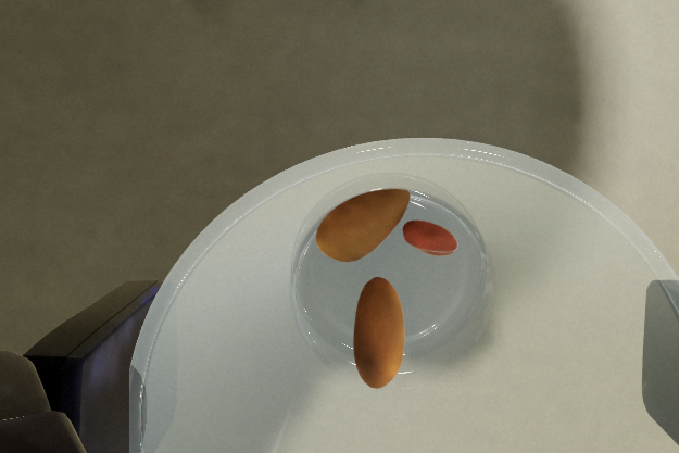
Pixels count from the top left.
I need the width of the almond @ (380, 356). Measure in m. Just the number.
0.012

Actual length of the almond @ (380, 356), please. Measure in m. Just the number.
0.025

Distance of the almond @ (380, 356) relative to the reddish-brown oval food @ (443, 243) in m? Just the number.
0.029

